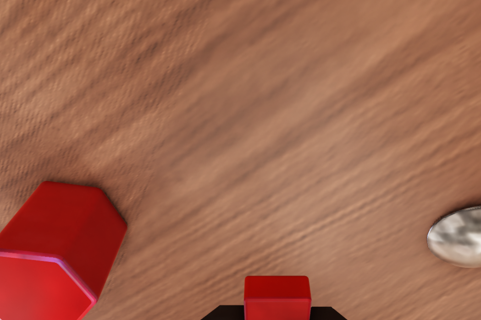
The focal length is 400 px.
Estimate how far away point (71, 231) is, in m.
0.13
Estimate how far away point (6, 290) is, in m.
0.13
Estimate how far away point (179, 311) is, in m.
0.20
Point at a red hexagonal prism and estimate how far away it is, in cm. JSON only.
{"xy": [49, 256], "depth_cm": 12.1}
